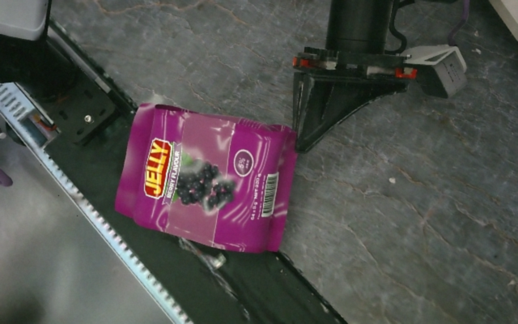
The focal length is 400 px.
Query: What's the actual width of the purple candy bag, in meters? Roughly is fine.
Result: 0.19 m
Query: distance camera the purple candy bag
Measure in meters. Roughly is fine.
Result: 0.41 m
